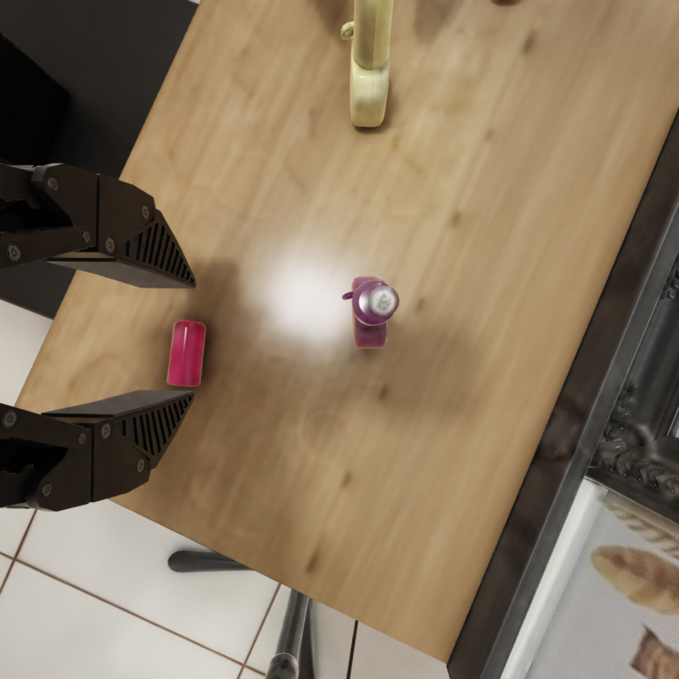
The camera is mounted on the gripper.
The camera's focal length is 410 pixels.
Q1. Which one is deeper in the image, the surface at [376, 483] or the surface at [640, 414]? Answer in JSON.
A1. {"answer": "surface at [376, 483]"}

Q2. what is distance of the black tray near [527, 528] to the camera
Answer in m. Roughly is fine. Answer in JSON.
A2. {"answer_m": 0.21}

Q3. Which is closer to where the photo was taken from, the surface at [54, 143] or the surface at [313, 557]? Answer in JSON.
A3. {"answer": "surface at [313, 557]"}

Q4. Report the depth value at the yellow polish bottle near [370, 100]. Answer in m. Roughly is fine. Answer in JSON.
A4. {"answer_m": 0.21}

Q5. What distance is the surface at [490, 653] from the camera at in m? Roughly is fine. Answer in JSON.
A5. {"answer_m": 0.20}

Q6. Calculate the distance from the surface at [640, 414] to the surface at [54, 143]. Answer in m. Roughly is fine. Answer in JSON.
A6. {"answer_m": 0.86}

